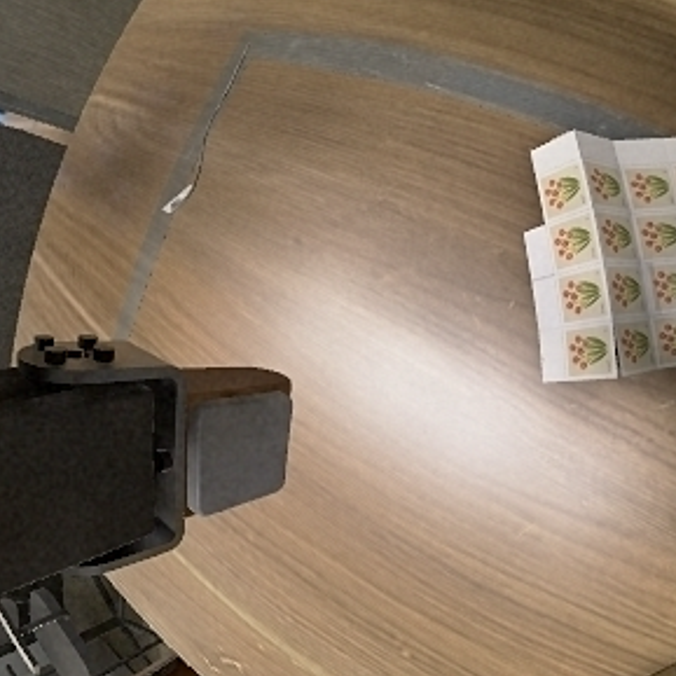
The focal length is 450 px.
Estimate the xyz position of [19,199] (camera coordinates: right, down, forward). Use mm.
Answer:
(-1108, -464, 1254)

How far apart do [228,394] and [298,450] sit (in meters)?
0.166

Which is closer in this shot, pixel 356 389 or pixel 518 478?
pixel 518 478

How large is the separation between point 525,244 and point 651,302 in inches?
2.42

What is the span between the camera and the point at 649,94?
0.505 feet

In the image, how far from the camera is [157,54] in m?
0.325

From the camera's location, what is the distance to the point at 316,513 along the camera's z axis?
236 millimetres

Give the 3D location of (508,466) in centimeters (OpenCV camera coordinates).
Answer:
(7.5, 5.8, 18.7)

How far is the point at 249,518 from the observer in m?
0.260

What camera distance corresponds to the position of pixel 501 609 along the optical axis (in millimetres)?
186

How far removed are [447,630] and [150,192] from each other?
34.3 centimetres

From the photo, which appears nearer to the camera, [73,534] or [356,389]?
[73,534]

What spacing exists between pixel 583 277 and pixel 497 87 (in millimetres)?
108

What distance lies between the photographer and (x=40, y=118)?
46.77 inches

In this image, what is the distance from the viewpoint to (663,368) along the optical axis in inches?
6.09

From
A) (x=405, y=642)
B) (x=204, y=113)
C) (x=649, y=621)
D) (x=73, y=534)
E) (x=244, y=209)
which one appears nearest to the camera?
(x=73, y=534)

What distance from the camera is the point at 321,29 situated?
0.242m
